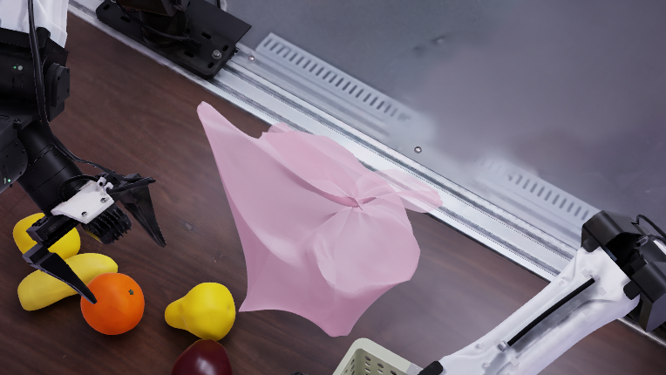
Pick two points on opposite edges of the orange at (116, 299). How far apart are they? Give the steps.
True size ≈ 7.1 cm
Endpoints: (90, 326), (135, 281)
Apparent size = sqrt((135 - 90)^2 + (326 - 281)^2) = 64 px
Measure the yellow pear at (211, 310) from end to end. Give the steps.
True size ≈ 6.9 cm
Endpoints: (180, 298), (234, 320)
Apparent size = sqrt((234 - 180)^2 + (320 - 298)^2) = 58 px
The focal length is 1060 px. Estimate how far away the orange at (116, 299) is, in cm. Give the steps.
Depth = focal length * true size / apparent size = 1060 * 7.1 / 64 = 117.6 cm
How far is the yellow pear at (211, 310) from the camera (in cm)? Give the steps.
Depth = focal length * true size / apparent size = 1060 * 6.9 / 58 = 126.1 cm
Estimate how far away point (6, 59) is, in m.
1.027
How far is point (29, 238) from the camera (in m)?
1.261
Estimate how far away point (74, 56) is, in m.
1.469
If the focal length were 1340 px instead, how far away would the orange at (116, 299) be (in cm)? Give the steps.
Depth = focal length * true size / apparent size = 1340 * 7.1 / 64 = 148.7 cm
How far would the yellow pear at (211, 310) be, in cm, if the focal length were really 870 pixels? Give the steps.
Depth = focal length * true size / apparent size = 870 * 6.9 / 58 = 103.5 cm
